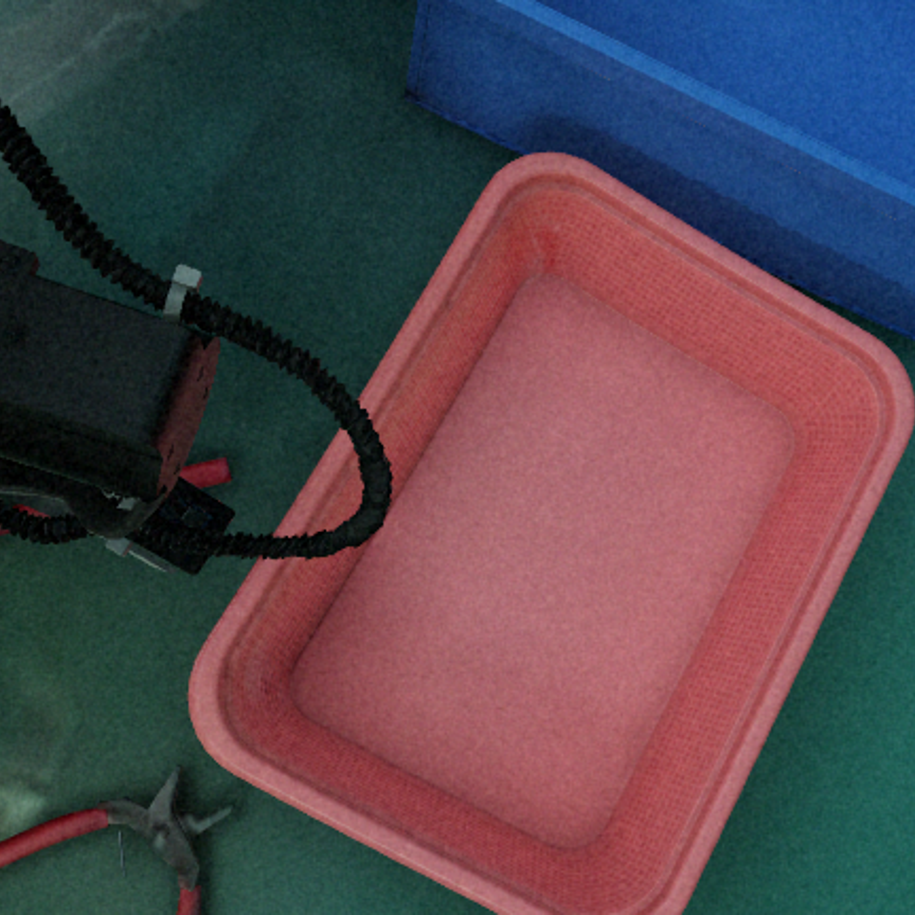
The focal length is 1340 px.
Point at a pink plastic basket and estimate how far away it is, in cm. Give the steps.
Pixel: (617, 687)
Edges: (393, 859), (756, 266)
Apparent size = sqrt((756 - 393)**2 + (859 - 266)**2) = 695 px
True size ~ 29.4 cm
Depth = focal length * true size / apparent size = 1340 * 29.4 / 695 = 56.7 cm
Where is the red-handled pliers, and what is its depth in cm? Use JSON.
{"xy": [166, 837], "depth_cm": 55.3}
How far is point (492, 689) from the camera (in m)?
0.597
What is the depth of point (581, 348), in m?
0.637
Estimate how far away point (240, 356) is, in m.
0.607
